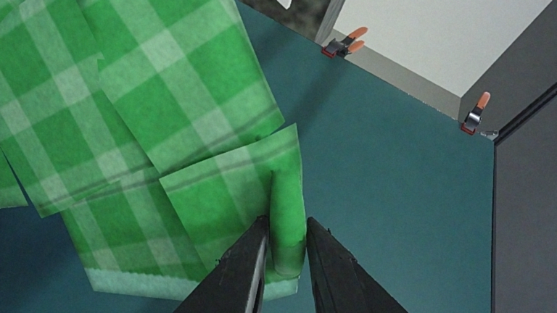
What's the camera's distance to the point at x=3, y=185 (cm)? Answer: 18.3 cm
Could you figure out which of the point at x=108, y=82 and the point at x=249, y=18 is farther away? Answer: the point at x=249, y=18
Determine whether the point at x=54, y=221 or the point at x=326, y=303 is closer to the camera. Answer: the point at x=326, y=303
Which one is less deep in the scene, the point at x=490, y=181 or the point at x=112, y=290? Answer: the point at x=112, y=290
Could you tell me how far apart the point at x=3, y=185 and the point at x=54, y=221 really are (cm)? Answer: 30.2 cm
